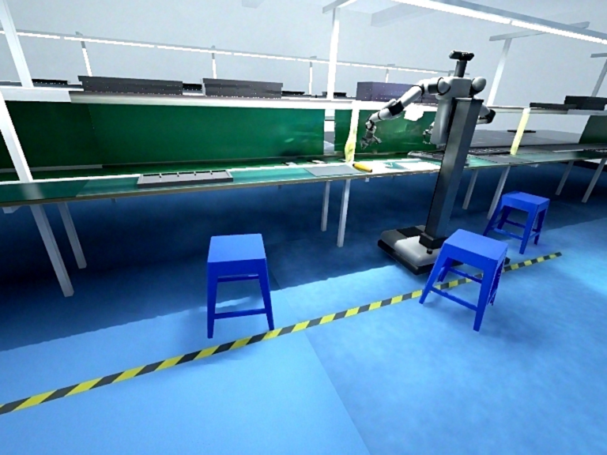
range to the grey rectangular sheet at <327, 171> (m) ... 1.97
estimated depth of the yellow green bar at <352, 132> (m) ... 2.12
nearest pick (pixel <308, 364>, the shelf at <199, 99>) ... pixel <308, 364>
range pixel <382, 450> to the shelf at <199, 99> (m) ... 1.94
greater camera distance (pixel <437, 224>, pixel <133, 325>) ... pixel <437, 224>
